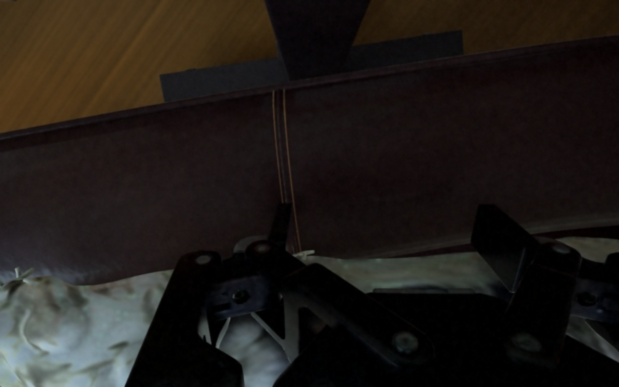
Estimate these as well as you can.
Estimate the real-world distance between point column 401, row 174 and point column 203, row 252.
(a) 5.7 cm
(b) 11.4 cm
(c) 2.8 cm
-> (b) 11.4 cm
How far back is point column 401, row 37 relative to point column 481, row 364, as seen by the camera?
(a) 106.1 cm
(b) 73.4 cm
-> (b) 73.4 cm
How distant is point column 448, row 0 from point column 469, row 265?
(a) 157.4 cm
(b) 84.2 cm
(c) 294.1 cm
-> (b) 84.2 cm
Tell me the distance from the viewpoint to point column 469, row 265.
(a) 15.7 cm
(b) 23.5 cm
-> (a) 15.7 cm
